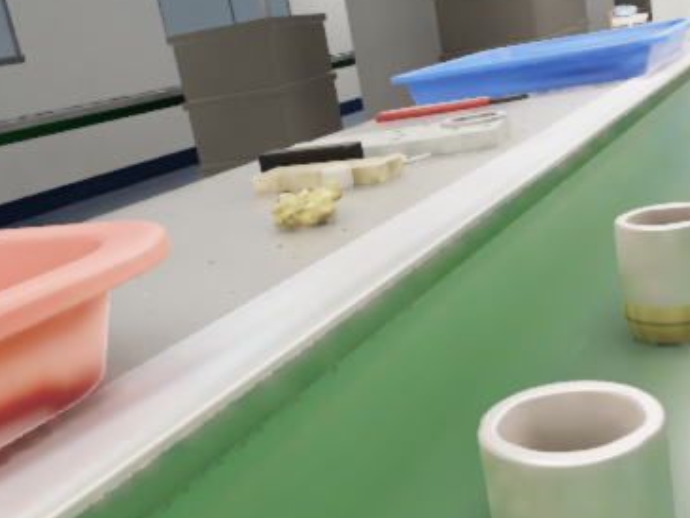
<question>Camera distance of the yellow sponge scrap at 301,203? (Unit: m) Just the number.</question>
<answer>0.385</answer>
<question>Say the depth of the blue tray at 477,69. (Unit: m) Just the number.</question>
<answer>0.797</answer>
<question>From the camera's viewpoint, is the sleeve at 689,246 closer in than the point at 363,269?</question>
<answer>Yes</answer>
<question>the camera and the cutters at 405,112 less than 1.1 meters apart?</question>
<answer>Yes</answer>
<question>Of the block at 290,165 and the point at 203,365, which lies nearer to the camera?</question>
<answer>point at 203,365</answer>
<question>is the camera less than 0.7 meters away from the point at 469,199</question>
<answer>Yes</answer>
